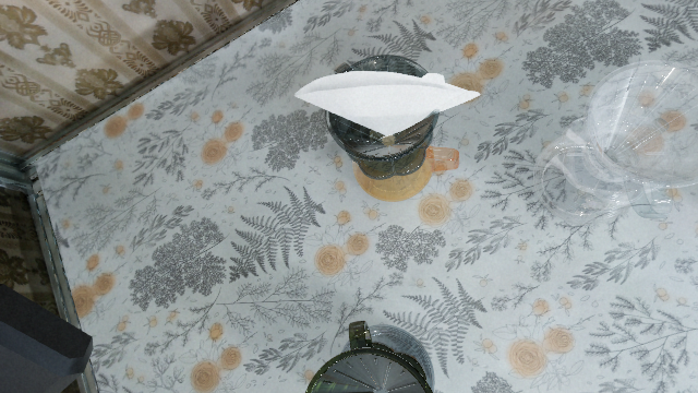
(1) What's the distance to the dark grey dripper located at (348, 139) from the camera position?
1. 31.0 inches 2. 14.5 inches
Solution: 2
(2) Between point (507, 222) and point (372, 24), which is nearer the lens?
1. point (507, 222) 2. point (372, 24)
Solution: 1
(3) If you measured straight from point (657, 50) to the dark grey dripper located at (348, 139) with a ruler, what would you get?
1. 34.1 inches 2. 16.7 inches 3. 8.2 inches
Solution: 2
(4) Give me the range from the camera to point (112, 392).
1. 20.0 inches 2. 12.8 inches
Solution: 1
